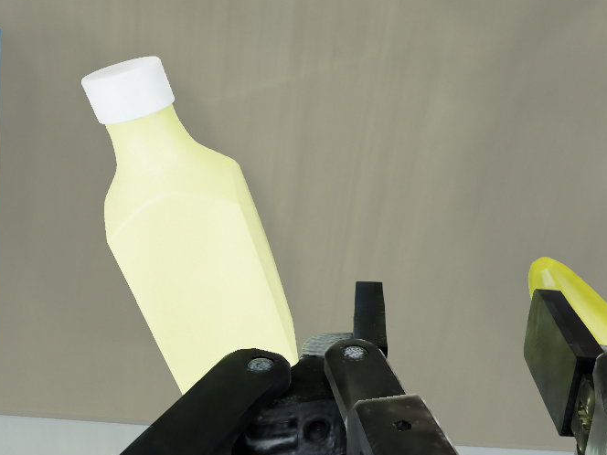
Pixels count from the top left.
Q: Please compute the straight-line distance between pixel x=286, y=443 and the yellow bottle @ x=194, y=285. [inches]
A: Roughly 4.5 in.
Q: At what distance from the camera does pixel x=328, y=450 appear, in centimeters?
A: I'd estimate 12.0 cm.
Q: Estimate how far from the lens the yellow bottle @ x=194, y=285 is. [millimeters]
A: Its depth is about 226 mm.
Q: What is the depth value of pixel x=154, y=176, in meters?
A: Its depth is about 0.213 m.
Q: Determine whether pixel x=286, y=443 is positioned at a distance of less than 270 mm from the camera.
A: yes
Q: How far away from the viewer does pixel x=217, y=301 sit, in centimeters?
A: I'd estimate 23.0 cm.
